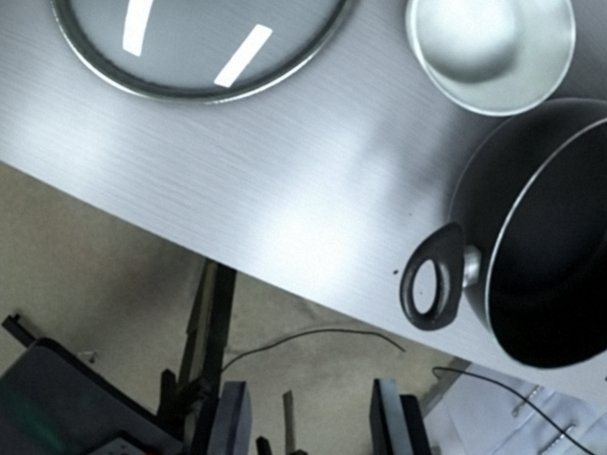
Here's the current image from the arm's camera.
1. Pixel (536, 27): how do the jaws need to move on all three axes to get there? Round it. Don't use digits.
eighteen centimetres right, fourteen centimetres up, twenty-three centimetres forward
2. So is the black pot seen at (535, 199) closer to the fingertips, or the glass lid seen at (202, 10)?
the glass lid
3. How big is the gap between the gripper tips and the white bowl seen at (485, 35)? Round it. Don't use digits.
thirty-one centimetres
